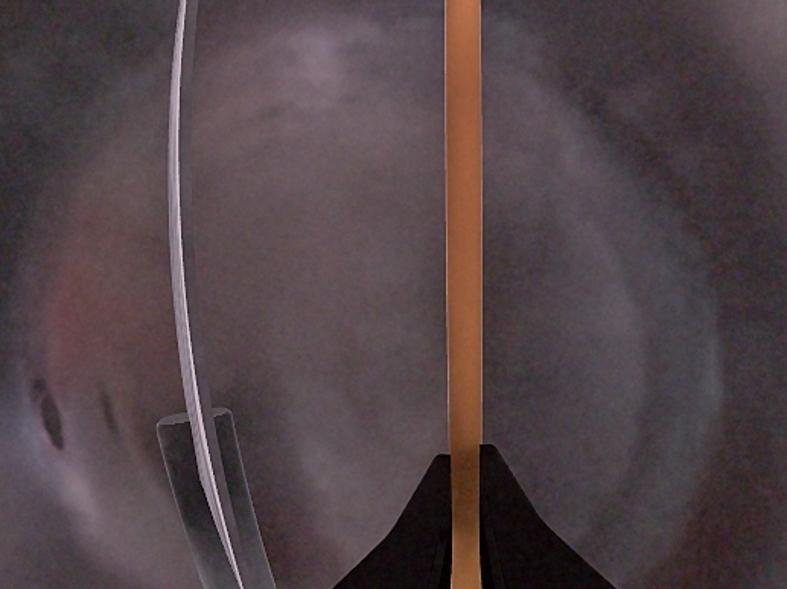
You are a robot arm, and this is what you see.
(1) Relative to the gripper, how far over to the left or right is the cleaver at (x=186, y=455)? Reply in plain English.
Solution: Around 7.6 centimeters left.
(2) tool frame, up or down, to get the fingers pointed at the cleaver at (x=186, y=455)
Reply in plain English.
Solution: The gripper should go down.
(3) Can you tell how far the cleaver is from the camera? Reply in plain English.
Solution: Looks like 12.4 centimeters.
